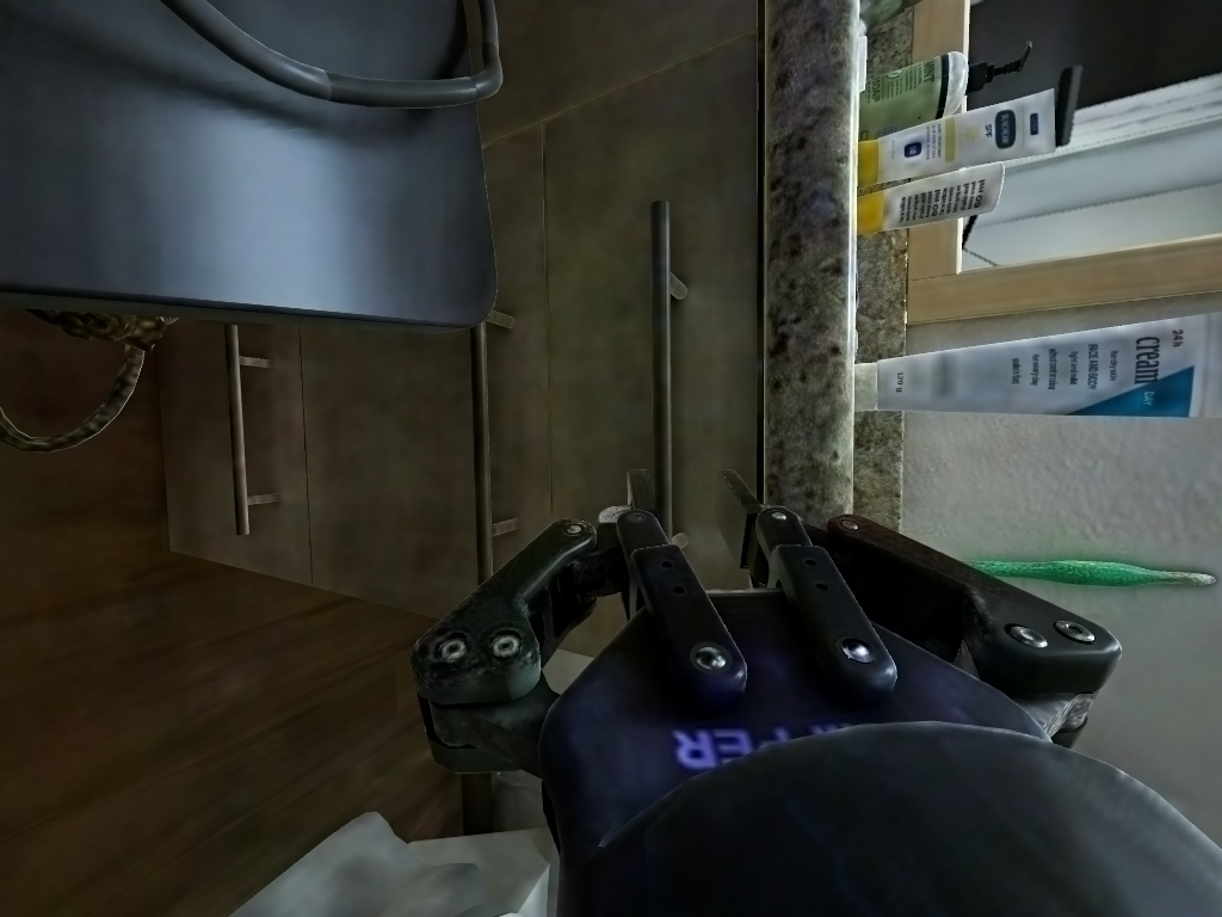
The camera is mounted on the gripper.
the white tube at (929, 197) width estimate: 4.0 cm
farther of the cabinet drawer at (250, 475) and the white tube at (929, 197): the cabinet drawer
